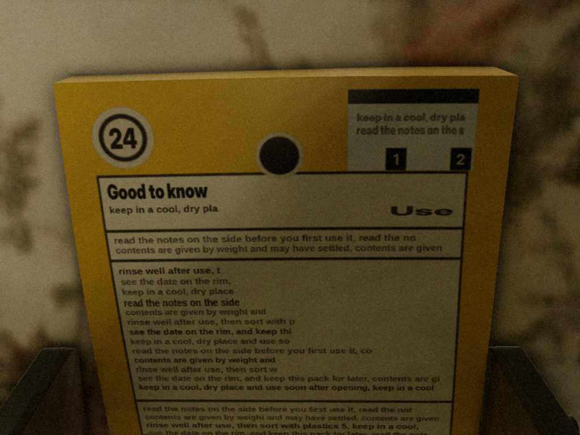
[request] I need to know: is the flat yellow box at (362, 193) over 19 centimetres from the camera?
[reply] no
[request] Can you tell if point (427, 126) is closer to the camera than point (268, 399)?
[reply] yes
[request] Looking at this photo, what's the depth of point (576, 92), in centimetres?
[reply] 10.5
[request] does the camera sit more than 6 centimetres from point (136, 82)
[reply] yes
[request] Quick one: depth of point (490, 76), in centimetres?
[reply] 9.3
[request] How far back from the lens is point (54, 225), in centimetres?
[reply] 11.2
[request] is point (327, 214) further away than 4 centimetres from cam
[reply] yes
